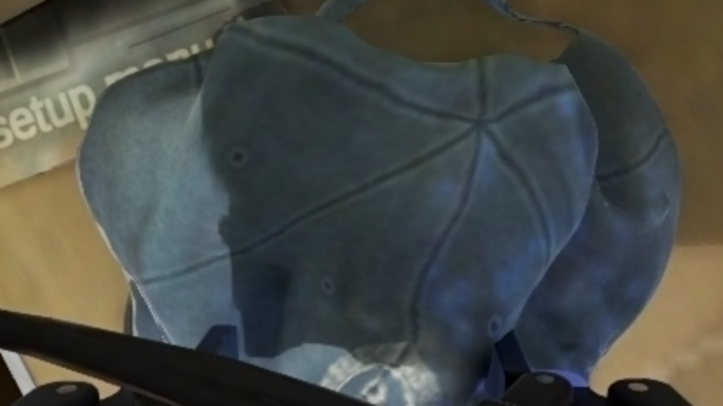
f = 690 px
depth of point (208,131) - 7.1 inches
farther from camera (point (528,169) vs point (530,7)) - point (530,7)
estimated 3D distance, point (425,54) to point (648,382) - 7.4 inches
